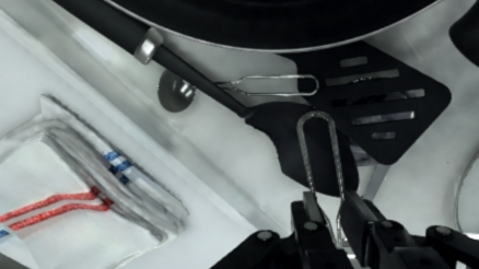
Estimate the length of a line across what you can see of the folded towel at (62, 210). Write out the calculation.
Real size ≈ 15.6 cm
Edge pixels: (5, 159), (125, 265)
Apparent size = √((125 − 5)² + (265 − 159)²) = 160 px
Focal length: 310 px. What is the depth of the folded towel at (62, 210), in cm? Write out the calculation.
Distance = focal length × real size / apparent size = 310 × 15.6 / 160 = 30.2 cm
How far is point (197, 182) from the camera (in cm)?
30.3
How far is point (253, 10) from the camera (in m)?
0.190
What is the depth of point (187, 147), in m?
0.297
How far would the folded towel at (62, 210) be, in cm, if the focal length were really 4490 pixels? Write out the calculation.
Distance = focal length × real size / apparent size = 4490 × 15.6 / 160 = 437.8 cm
